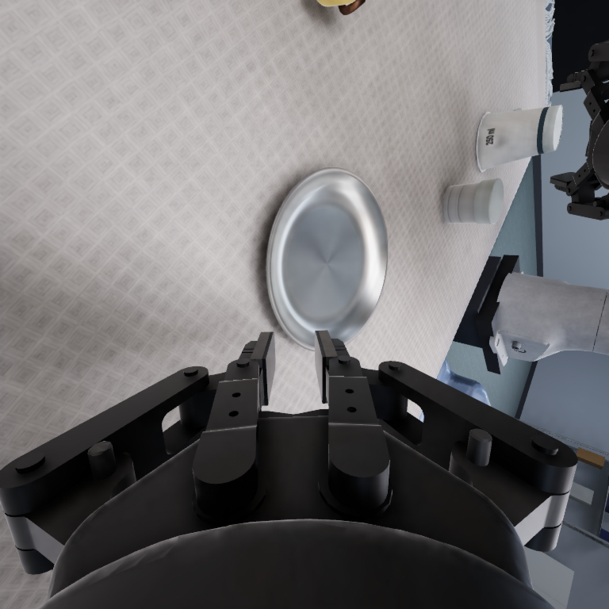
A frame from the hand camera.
(1) Range to the white cup at 541,129 (centimeters)?
Solution: 36.1 centimetres.
(2) What depth does the camera see the steel plate at 333,273 at (centimeters)?
Solution: 24.8 centimetres.
(3) Length of the straight line joining the small cylindrical container at 457,195 and the steel plate at 333,273 (centimeters)?
Solution: 21.9 centimetres.
(4) Find the depth of the small cylindrical container at 457,195. (Unit: centimeters)
Solution: 35.4 centimetres.
(5) How much further from the lens than the surface at 155,436 is the surface at 604,109 (centimeters)?
Solution: 16.1 centimetres.
(6) Camera distance of the surface at 591,215 (centimeters)?
Solution: 28.8 centimetres.
